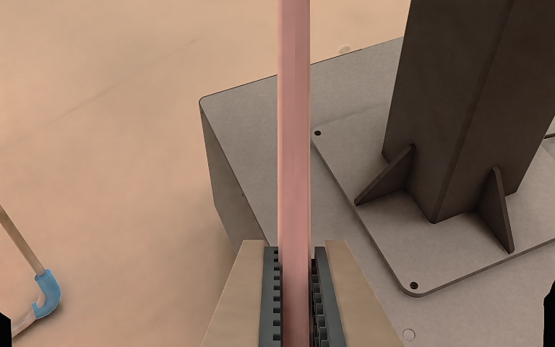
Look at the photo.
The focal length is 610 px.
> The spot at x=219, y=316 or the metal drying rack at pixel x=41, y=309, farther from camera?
metal drying rack at pixel x=41, y=309
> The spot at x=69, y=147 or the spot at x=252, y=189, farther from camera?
spot at x=69, y=147
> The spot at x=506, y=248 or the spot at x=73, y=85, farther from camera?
spot at x=73, y=85
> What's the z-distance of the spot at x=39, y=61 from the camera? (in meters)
1.314
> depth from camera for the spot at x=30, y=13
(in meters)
1.415
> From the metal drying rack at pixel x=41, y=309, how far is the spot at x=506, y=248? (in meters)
0.676
